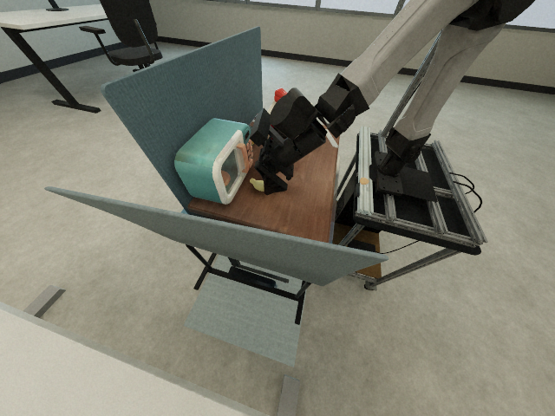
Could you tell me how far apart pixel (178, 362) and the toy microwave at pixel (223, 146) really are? about 98 cm
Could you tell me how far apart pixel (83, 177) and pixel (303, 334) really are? about 205 cm
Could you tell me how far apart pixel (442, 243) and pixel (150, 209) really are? about 71 cm
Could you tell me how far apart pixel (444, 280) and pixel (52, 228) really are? about 256 cm
